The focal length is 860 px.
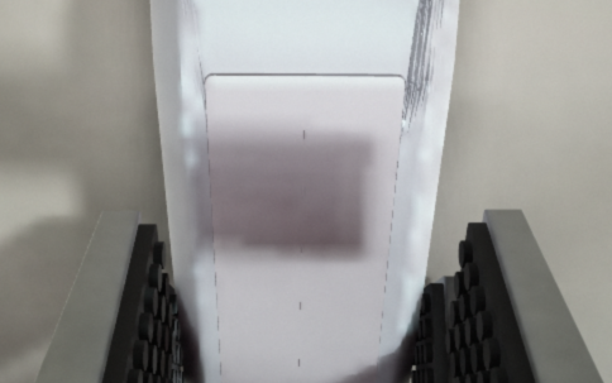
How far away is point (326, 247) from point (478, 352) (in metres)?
0.037

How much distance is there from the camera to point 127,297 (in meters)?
0.090

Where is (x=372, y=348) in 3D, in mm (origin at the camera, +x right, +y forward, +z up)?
(11, 137, -25)

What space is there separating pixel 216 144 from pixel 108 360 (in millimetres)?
39

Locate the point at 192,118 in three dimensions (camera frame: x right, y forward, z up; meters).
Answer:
(-0.015, 0.111, 0.010)

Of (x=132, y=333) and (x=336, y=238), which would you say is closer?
(x=132, y=333)

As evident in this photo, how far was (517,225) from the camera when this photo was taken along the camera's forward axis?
0.099 m

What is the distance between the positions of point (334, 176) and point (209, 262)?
2.4 cm

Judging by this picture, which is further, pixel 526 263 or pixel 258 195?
pixel 258 195

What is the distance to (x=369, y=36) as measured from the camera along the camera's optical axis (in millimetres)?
107

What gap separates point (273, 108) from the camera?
11.0 centimetres

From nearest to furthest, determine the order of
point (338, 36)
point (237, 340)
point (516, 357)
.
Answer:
point (516, 357) < point (338, 36) < point (237, 340)

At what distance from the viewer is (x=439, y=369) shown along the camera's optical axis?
0.440 ft

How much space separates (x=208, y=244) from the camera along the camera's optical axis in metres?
0.124

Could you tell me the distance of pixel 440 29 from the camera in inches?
4.26

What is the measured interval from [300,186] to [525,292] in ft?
0.126

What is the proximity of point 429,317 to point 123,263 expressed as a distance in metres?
0.063

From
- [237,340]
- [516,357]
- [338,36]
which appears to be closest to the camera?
[516,357]

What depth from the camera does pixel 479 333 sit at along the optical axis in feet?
0.298

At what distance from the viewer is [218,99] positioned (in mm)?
109

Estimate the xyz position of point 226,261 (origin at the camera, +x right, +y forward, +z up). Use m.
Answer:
(-0.012, 0.126, -0.010)

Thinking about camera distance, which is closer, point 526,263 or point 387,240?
point 526,263

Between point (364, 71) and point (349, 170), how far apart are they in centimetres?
1.5
